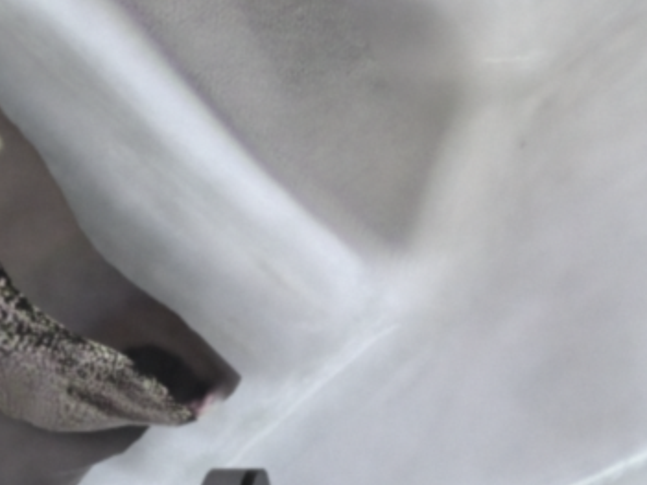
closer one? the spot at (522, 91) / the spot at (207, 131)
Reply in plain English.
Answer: In this photo, of the spot at (522, 91) and the spot at (207, 131), the one closer to the camera is the spot at (207, 131).
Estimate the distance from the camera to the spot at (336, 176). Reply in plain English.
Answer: In this image, the depth of the spot at (336, 176) is roughly 27.3 centimeters.
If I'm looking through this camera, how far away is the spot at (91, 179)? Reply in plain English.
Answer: The depth of the spot at (91, 179) is 25.7 centimeters.
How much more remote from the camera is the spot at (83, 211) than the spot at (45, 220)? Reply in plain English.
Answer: In this image, the spot at (83, 211) is behind the spot at (45, 220) by roughly 4.1 centimeters.
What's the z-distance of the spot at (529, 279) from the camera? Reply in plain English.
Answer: The spot at (529, 279) has a depth from the camera of 24.2 centimeters.
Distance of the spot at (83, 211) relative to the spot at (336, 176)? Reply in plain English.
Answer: The spot at (336, 176) and the spot at (83, 211) sit about 8.6 centimeters from each other.
